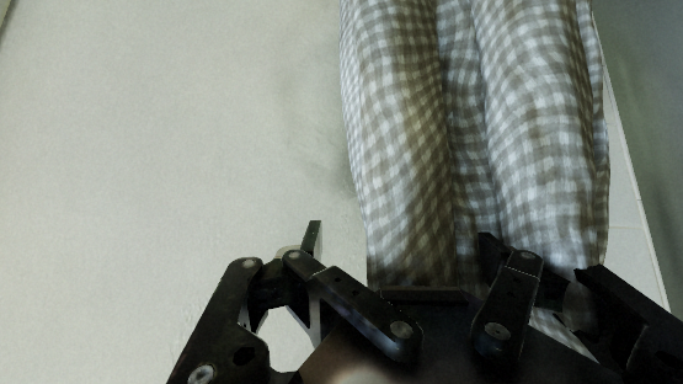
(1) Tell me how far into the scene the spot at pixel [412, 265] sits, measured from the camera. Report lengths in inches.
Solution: 4.4
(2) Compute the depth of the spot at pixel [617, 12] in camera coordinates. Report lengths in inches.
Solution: 18.3
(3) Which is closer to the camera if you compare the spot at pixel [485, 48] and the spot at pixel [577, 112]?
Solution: spot at pixel [577, 112]
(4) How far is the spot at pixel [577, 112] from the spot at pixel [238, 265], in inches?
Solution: 6.6
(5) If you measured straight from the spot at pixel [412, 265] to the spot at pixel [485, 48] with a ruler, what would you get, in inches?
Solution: 4.9
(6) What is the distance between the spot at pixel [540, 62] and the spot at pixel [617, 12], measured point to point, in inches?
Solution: 23.9
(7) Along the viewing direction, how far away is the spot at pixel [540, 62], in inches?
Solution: 4.8
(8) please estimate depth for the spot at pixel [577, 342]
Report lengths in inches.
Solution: 4.0
